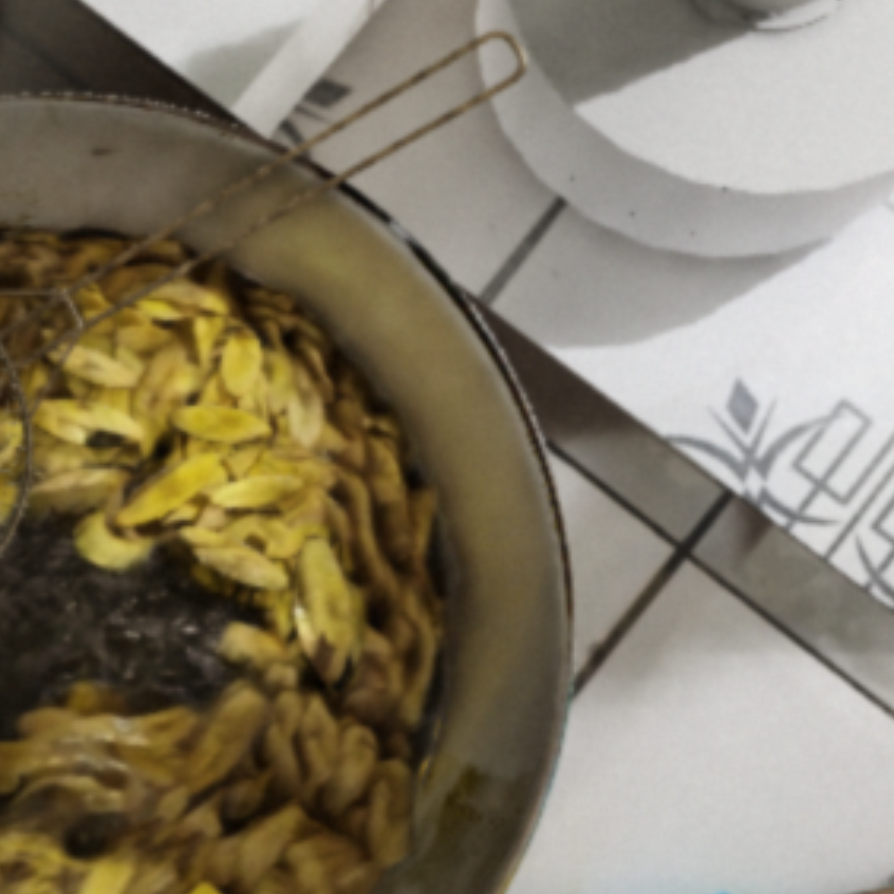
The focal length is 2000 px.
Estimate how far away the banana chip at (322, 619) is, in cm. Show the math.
Physical span: about 8.6 cm
Opposite edges: (310, 532), (332, 684)
Span in pixels = sqrt((332 - 310)^2 + (684 - 532)^2) = 154 px
Depth = focal length * physical span / span in pixels = 2000 * 8.6 / 154 = 111.7 cm
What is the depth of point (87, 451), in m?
1.157
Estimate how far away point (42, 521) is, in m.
1.163
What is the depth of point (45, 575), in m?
1.160
